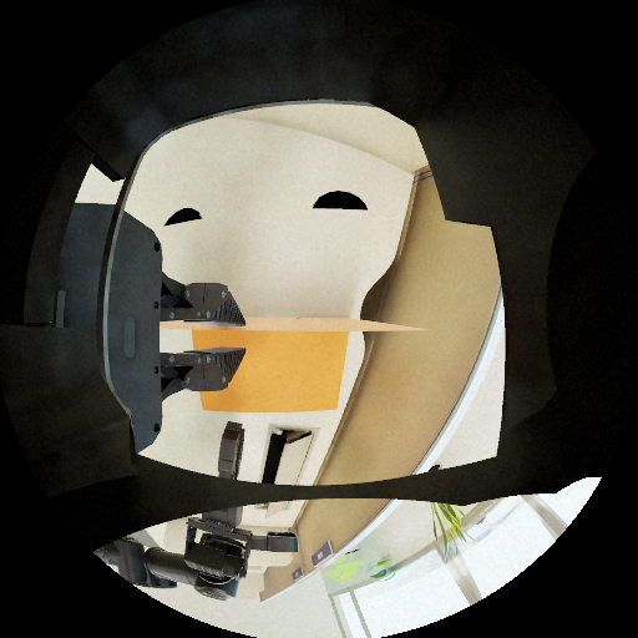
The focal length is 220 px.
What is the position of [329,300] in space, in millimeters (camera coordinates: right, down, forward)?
(22, -38, 466)

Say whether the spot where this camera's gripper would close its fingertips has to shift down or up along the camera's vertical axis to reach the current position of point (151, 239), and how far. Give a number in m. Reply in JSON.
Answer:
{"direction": "up", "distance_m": 0.046}

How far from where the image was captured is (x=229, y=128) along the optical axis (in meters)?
0.32

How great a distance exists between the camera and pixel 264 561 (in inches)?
19.77

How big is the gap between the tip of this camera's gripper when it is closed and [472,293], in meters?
0.33

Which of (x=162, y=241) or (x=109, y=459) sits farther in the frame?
(x=162, y=241)

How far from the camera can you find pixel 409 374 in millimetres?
387

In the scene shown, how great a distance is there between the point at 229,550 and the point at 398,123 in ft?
2.59

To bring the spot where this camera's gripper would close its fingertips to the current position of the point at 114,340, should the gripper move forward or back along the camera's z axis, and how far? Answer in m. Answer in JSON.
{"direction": "back", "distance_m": 0.155}

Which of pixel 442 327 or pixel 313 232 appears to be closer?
pixel 442 327

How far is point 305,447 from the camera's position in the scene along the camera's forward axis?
1.830ft

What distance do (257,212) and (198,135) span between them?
23.6 centimetres

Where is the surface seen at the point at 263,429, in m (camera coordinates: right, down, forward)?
(-0.144, 0.286, 0.521)

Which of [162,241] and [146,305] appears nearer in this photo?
[146,305]

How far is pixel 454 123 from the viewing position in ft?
0.05

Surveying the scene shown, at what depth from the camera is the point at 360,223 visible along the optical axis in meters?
0.43

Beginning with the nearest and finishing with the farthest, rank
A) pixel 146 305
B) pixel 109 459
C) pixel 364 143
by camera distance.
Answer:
pixel 109 459, pixel 146 305, pixel 364 143

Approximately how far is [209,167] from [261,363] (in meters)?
0.43

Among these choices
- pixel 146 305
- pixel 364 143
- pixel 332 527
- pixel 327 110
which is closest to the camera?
pixel 146 305

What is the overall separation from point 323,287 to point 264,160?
0.961 feet

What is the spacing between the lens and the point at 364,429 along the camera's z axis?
483 millimetres

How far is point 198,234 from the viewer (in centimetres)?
37.2

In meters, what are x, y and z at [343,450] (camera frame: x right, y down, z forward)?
(0.068, 0.368, 0.551)

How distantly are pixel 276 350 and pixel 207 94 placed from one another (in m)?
0.47

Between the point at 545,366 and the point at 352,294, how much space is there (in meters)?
0.47

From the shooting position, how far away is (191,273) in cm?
38.9

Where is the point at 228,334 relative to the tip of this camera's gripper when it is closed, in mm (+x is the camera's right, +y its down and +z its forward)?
(-105, 15, 235)
